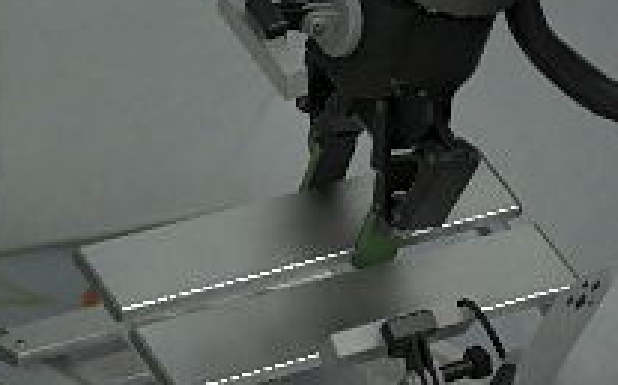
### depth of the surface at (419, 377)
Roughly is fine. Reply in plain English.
The camera sees the surface at (419, 377) at a depth of 275 cm.

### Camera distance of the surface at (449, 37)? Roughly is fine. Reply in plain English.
The camera sees the surface at (449, 37) at a depth of 294 cm.

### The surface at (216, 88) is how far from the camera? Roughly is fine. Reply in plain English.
Relative to the camera, the surface at (216, 88) sits at a depth of 333 cm.

